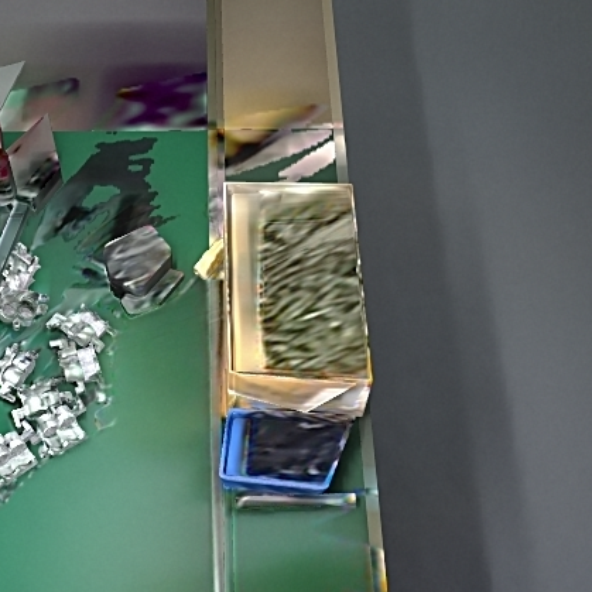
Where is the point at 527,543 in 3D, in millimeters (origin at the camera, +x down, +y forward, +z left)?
(576, 2484, -537)

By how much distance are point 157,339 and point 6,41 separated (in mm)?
816

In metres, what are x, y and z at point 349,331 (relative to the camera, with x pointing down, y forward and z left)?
(0.060, 1.796, -0.089)

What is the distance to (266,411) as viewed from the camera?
177.5 cm

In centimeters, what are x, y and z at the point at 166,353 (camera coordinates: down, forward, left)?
(10.4, 188.8, 23.3)

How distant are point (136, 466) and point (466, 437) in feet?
3.595

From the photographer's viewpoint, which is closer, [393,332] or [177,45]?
[177,45]

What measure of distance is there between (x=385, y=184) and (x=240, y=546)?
154.1 centimetres

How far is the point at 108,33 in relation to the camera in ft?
7.548

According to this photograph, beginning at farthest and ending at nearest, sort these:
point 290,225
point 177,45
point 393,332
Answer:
point 393,332, point 177,45, point 290,225

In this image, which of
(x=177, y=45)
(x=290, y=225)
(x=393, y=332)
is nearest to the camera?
(x=290, y=225)

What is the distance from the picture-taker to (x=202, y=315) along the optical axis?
193.6cm

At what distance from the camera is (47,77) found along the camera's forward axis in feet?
7.293

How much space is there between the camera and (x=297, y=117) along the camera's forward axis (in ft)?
7.221

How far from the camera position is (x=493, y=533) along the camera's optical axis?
2.491m

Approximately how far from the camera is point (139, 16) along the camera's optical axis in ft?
7.656

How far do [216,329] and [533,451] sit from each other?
1.049 m

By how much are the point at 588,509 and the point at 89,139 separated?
143.7cm

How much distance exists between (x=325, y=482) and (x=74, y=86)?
3.371ft

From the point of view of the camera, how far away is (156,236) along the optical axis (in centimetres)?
194.6

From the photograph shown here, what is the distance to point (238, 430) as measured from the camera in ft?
5.823

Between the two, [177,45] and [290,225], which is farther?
[177,45]
